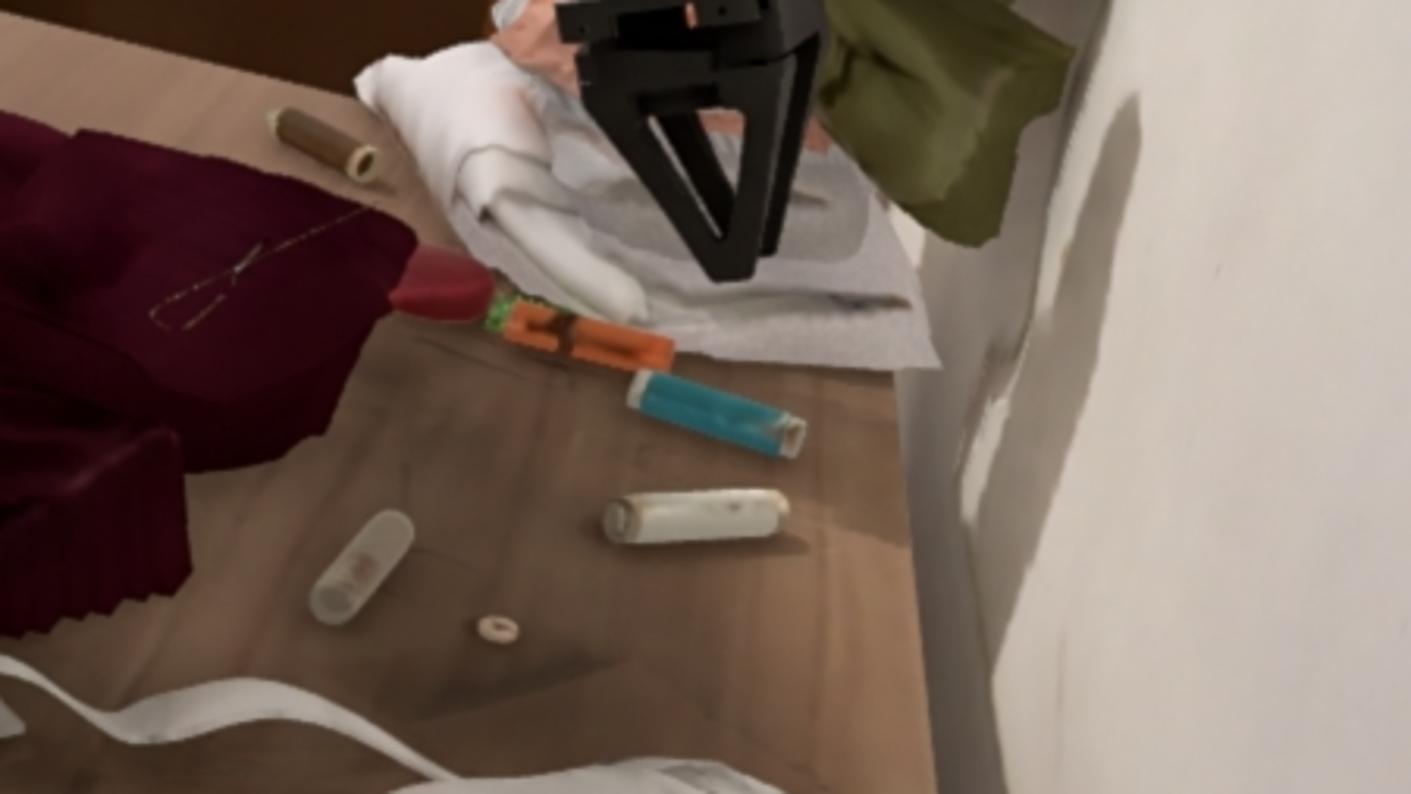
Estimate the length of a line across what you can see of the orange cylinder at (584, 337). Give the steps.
True span ≈ 5.8 cm
Edge pixels: (508, 319), (670, 358)
Span in pixels = √((670 - 508)² + (358 - 319)²) = 167 px
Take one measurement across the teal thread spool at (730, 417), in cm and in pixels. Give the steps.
True span ≈ 6.1 cm
Edge pixels: (630, 385), (802, 440)
Span in pixels = √((802 - 630)² + (440 - 385)²) = 181 px
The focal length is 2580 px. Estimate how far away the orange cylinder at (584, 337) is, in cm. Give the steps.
Distance from the camera = focal length · true span / span in pixels = 2580 · 5.8 / 167 = 89.6 cm
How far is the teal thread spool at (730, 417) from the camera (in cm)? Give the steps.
Distance from the camera = focal length · true span / span in pixels = 2580 · 6.1 / 181 = 87.0 cm
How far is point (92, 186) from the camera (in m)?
0.775
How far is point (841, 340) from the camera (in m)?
0.972
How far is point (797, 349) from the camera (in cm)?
96.4
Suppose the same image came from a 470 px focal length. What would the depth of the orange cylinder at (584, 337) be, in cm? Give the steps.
Distance from the camera = focal length · true span / span in pixels = 470 · 5.8 / 167 = 16.3 cm
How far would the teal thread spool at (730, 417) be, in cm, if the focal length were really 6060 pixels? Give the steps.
Distance from the camera = focal length · true span / span in pixels = 6060 · 6.1 / 181 = 204.2 cm
